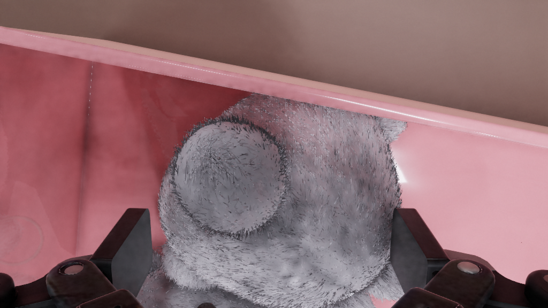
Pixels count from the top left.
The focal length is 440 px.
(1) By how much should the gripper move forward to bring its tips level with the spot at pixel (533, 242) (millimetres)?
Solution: Something like 48 mm.
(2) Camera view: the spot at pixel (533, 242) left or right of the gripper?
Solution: For the spot at pixel (533, 242), it's right.
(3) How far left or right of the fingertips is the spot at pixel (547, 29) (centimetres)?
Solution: 12.4 cm right, roughly.
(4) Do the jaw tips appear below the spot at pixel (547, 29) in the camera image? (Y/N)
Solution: Y.
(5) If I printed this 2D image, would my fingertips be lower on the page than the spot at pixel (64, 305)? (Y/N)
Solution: N.
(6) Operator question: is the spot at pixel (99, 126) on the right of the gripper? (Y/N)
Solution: N.
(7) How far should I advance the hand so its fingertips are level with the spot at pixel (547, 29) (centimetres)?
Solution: 5.4 cm ahead.
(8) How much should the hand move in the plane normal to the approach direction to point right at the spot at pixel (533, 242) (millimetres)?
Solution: Move the gripper 133 mm right and 34 mm down.
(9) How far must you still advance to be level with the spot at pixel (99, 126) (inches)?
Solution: 1.9 in or so.
